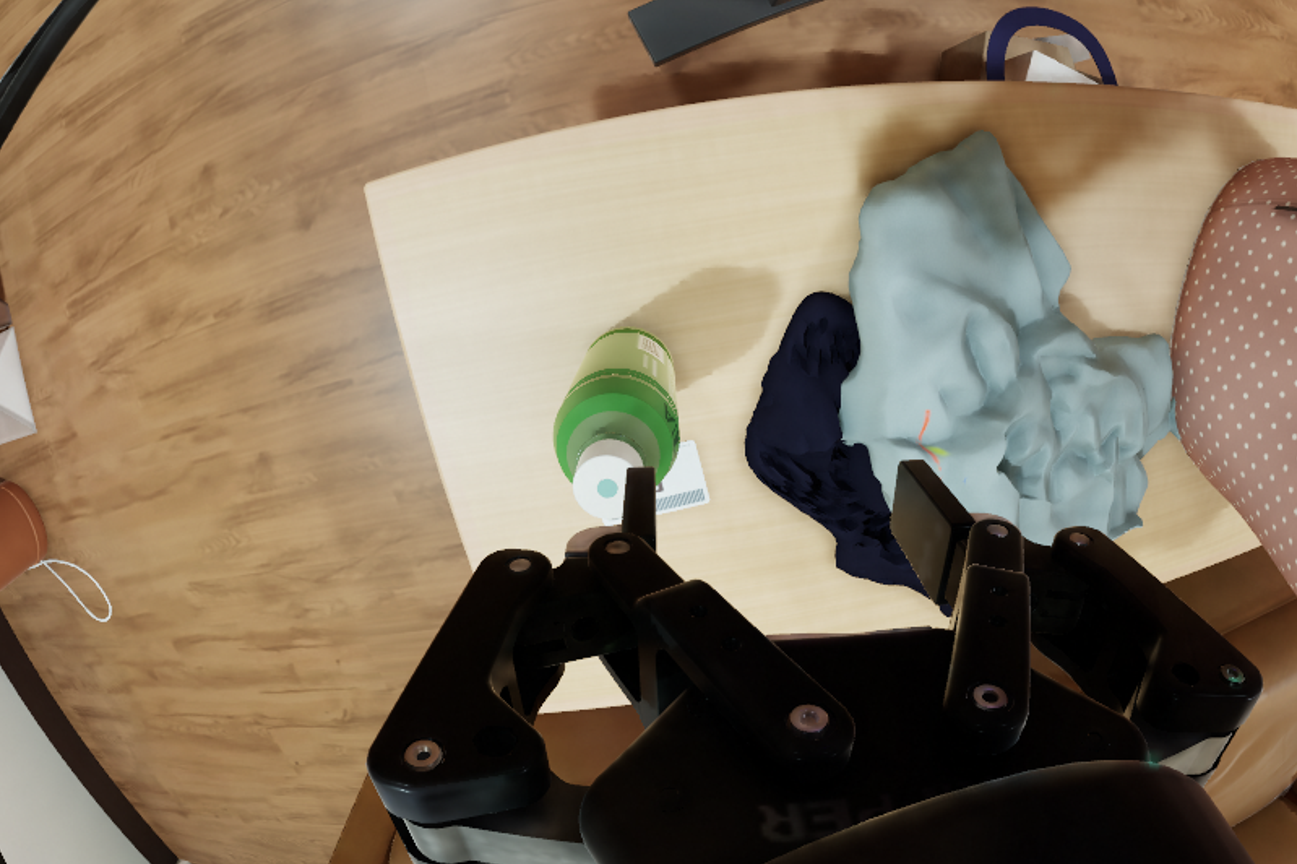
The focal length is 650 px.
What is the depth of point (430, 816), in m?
0.072
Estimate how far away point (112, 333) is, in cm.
88.9
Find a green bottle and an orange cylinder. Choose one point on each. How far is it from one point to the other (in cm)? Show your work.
Green bottle: pixel (640, 411), depth ≈ 30.7 cm
Orange cylinder: pixel (0, 533), depth ≈ 90.1 cm
Difference in the image plane ≈ 144.9 cm
Depth difference = 90.1 − 30.7 = 59.4 cm
Total distance = √(difference in the image plane² + depth difference²) = √(144.9² + 59.4²) = 156.6 cm
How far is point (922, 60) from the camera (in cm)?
76.4
